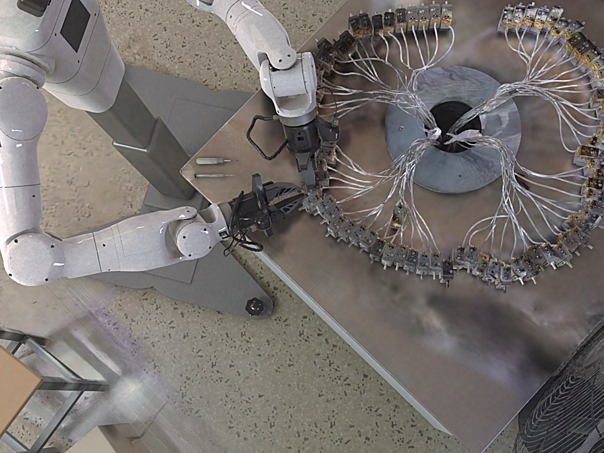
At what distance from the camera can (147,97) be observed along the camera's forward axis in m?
2.67

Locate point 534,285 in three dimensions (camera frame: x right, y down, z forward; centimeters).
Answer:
(50.0, 12.6, 153.2)

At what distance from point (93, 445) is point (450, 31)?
155.5 centimetres

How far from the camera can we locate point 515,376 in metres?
1.49

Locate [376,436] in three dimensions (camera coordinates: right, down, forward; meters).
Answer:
(0.246, 0.697, 2.360)

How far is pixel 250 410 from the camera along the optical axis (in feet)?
7.93

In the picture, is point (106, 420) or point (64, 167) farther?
point (64, 167)

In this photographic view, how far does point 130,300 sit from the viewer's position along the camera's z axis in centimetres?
254.3

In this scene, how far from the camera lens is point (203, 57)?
2743mm

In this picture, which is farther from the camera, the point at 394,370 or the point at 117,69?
the point at 117,69

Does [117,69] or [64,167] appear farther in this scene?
[64,167]

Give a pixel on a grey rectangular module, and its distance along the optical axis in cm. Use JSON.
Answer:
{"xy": [313, 199], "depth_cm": 156.3}

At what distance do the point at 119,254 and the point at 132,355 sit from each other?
3.857 ft

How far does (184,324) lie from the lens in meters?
2.50

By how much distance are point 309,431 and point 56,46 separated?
5.031 ft

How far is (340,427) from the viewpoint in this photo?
93.57 inches

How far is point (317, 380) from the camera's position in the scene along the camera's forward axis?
242.0 centimetres

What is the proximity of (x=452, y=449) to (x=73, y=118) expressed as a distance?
1831mm
